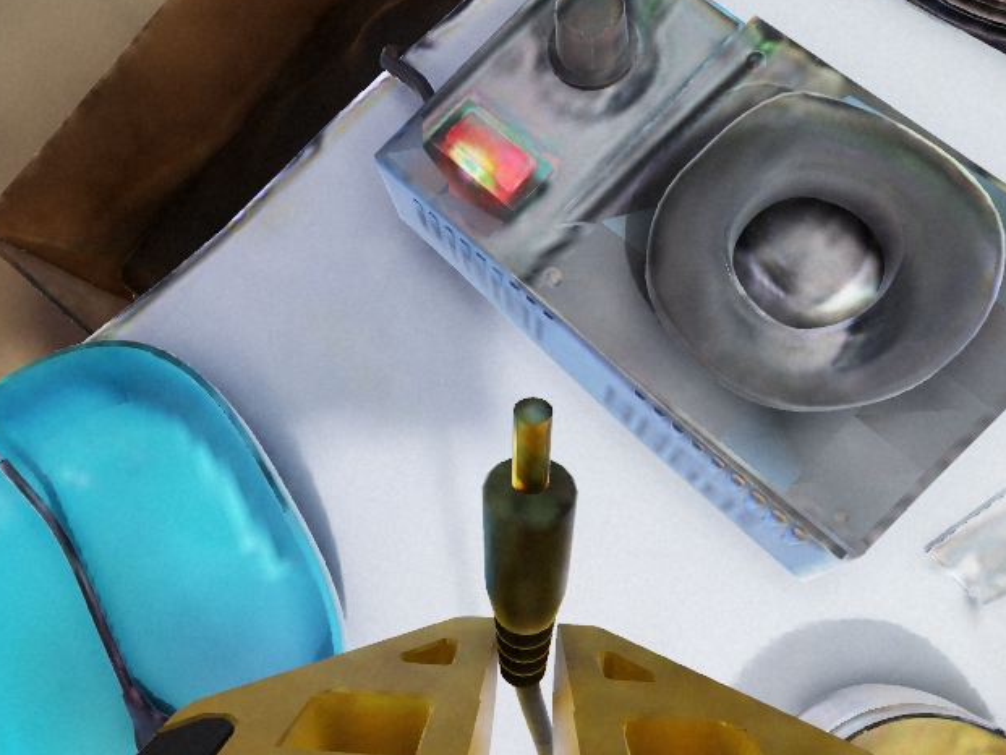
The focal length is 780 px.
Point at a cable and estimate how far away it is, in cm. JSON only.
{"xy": [132, 694], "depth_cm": 22.0}
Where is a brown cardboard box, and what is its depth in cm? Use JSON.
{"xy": [78, 172], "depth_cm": 61.5}
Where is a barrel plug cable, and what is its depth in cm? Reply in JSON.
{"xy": [543, 553], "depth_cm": 7.1}
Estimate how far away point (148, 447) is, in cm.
24.0
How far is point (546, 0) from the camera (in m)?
0.205
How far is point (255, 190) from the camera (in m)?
0.677
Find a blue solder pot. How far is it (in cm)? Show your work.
Position in the image: (715, 188)
Edges: (516, 10), (974, 442)
Size in the image = sqrt((974 - 516)**2 + (442 - 10)**2) = 630 px
Real size ~ 15.0 cm
Depth = focal length * real size / size in the image = 780 * 15.0 / 630 = 18.6 cm
